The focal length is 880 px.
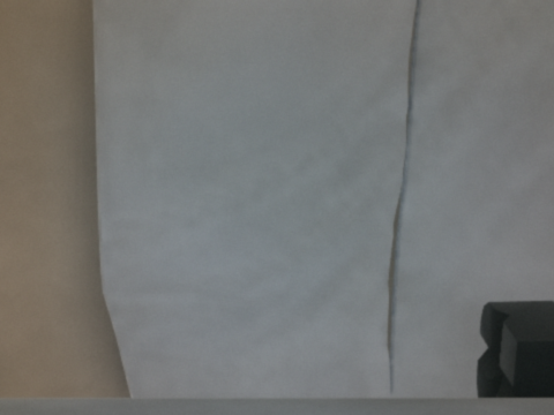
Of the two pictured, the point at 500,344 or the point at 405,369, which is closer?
the point at 500,344

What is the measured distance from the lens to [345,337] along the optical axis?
0.622ft

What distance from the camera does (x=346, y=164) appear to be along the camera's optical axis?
18.2 cm

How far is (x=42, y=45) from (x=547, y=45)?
0.335 ft

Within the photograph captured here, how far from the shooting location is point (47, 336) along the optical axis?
181 mm

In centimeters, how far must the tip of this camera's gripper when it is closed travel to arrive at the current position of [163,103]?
5.0

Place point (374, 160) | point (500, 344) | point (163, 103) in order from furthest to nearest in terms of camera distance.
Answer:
point (374, 160) → point (163, 103) → point (500, 344)

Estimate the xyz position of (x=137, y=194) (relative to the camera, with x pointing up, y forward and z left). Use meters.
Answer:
(0.003, 0.167, 0.027)

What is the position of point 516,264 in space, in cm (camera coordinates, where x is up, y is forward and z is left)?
(-1.3, 20.1, -5.4)

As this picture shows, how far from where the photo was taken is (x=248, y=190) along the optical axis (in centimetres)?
17.6

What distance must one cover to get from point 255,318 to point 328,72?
0.053 meters

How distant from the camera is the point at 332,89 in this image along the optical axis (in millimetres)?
177

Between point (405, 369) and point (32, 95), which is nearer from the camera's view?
point (32, 95)

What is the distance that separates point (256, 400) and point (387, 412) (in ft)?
0.039

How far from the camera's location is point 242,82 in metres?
0.167

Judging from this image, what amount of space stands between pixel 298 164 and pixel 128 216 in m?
0.036

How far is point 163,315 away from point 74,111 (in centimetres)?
4.4

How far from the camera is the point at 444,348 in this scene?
0.199 meters

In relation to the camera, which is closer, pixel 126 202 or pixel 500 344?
pixel 500 344

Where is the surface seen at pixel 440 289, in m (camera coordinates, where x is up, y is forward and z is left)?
(-0.018, 0.198, -0.037)

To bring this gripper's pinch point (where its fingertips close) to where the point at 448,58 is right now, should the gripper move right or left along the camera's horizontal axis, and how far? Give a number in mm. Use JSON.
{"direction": "right", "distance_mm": 42}

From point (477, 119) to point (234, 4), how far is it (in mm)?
59

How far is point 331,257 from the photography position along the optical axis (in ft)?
0.608

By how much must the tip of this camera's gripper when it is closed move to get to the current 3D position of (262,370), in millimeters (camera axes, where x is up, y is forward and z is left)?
(-14, 51, -4)

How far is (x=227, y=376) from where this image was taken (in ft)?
0.601

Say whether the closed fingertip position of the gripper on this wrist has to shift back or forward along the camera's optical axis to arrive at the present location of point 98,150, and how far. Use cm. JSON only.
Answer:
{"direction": "forward", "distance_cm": 2.7}

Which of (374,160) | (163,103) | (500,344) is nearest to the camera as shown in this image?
(500,344)
